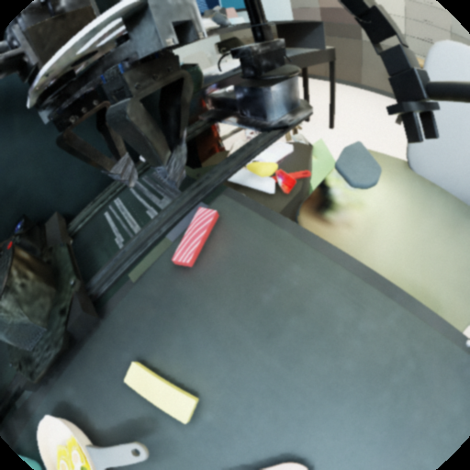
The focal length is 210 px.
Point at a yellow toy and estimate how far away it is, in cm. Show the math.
Position in the image: (261, 169)
Edge pixels: (247, 169), (276, 169)
Size in pixels = 276 - 247 = 29 px
True size ≈ 8.8 cm
Distance from the camera = focal length · true size / size in pixels = 210 · 8.8 / 29 = 63.7 cm
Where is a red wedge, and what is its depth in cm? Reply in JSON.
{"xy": [289, 184], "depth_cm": 58.3}
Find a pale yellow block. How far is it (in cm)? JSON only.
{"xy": [157, 395], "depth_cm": 14.5}
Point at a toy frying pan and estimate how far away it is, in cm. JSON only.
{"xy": [129, 451], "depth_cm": 9.4}
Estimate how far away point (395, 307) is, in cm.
15.4
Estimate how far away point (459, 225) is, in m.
0.366
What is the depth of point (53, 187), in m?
0.300
